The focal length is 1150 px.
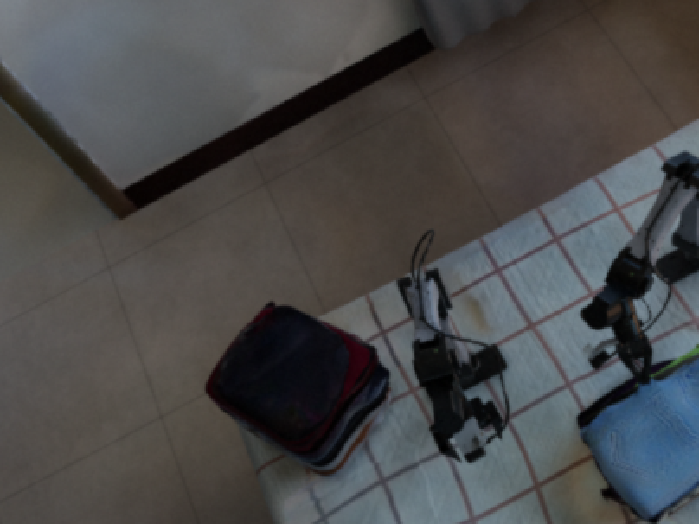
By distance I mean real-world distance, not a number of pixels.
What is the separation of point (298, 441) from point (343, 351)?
22.2cm

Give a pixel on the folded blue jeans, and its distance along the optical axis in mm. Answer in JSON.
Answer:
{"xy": [670, 414], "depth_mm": 2402}

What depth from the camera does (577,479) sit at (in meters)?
2.578

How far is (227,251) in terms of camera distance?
371.7 cm

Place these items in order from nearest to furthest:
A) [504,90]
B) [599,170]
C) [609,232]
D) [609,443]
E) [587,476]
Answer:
[609,443] → [587,476] → [609,232] → [599,170] → [504,90]

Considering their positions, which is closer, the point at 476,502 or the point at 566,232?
the point at 476,502

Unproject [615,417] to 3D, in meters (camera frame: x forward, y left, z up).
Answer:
(2.428, -0.560, -0.328)

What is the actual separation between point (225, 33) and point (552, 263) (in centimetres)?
125.7

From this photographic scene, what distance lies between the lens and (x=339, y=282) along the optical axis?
11.641ft

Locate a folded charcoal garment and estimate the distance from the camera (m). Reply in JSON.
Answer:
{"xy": [275, 388], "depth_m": 2.525}

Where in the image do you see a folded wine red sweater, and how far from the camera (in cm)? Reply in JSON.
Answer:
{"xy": [359, 367], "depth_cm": 253.9}

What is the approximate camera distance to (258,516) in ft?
10.785

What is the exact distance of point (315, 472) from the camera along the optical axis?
2704 mm

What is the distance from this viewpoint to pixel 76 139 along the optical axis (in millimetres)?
3524

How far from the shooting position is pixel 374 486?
269.7 cm

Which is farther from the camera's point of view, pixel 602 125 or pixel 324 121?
pixel 324 121

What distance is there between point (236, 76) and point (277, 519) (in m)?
1.474

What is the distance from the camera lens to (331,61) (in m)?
3.697

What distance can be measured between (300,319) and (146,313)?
124.5 cm

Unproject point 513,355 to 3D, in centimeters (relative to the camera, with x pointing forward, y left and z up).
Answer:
(274.5, -39.0, -22.3)
